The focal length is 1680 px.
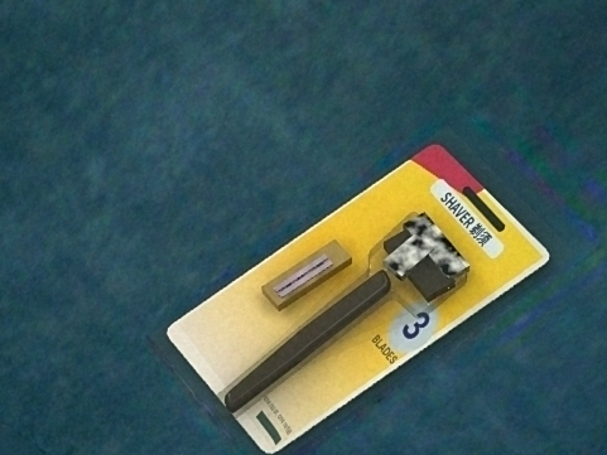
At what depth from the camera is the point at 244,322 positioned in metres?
0.833

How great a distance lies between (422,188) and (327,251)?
6.3 cm

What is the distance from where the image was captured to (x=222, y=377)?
817 millimetres

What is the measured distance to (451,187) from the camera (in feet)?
2.839

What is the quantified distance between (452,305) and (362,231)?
6.3 cm

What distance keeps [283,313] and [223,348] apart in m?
0.035

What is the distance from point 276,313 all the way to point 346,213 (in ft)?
0.220

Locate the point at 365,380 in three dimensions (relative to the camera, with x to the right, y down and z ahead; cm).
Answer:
(3.0, 7.3, 80.9)

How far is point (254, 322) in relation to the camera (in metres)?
0.832

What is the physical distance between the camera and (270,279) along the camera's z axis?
845 millimetres

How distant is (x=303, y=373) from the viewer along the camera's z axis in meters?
0.814

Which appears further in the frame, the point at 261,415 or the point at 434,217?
the point at 434,217

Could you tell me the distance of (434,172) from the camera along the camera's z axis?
871mm

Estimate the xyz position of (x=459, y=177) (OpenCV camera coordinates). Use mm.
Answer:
(80, -26, 868)

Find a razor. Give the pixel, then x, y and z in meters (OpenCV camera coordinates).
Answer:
[290, 329], at (-0.006, 0.049, 0.810)

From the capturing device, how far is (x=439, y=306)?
0.828m

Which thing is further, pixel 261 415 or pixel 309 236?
pixel 309 236
